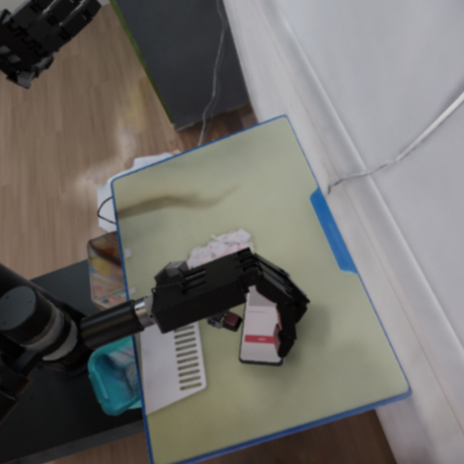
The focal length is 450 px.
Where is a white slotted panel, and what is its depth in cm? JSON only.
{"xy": [159, 344], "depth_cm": 85.3}
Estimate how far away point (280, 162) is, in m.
0.981
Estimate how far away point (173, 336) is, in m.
0.852
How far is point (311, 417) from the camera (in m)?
0.729
